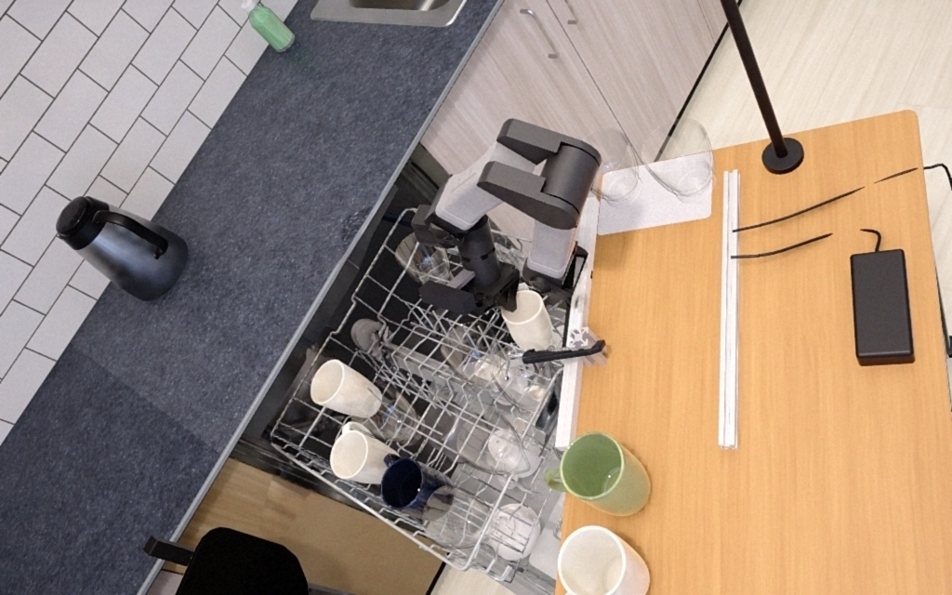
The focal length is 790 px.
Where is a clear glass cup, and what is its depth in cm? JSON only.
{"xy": [392, 408], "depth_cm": 143.2}
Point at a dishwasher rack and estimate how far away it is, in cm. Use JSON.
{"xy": [376, 346], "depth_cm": 156.4}
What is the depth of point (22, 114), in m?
1.497
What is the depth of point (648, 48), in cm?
191.4
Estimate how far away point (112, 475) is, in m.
1.397
